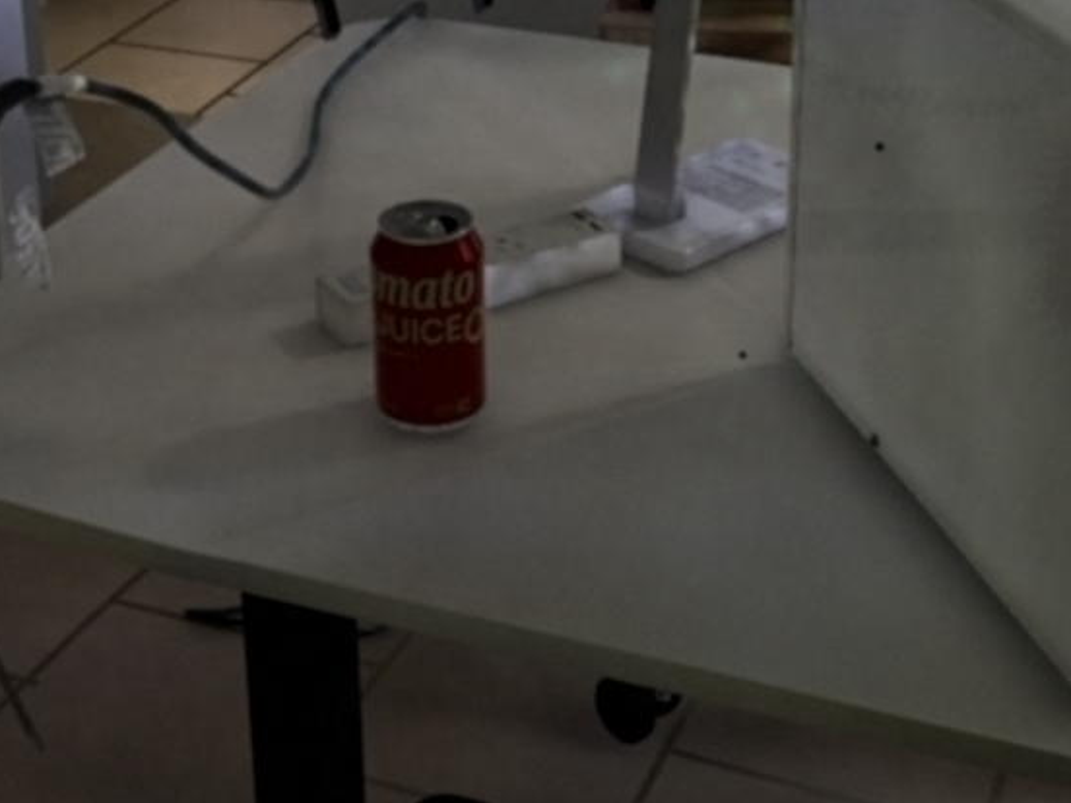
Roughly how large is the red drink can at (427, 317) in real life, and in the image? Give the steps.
True span ≈ 13.2 cm
Opposite edges: (425, 200), (430, 432)
Span in pixels = √((430 - 425)² + (432 - 200)²) = 232 px
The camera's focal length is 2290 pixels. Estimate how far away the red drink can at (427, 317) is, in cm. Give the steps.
Depth = focal length · true span / span in pixels = 2290 · 13.2 / 232 = 130.3 cm
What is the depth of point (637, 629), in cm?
113.0
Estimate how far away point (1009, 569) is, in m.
1.101
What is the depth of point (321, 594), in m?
1.178
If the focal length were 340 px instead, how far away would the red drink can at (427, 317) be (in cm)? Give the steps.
Depth = focal length · true span / span in pixels = 340 · 13.2 / 232 = 19.3 cm
